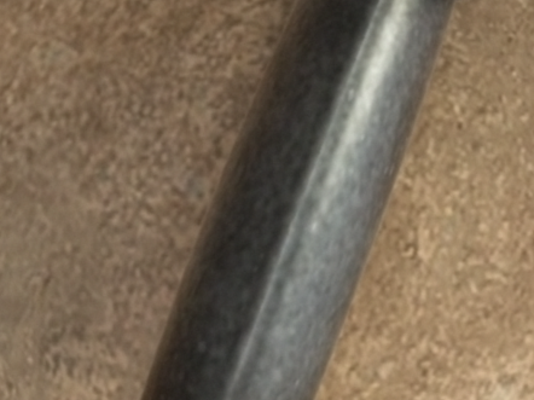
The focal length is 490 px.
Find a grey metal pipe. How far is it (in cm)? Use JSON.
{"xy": [372, 30], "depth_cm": 14.3}
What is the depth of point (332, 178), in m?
0.14
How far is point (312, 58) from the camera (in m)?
0.14
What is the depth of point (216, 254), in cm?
14.1
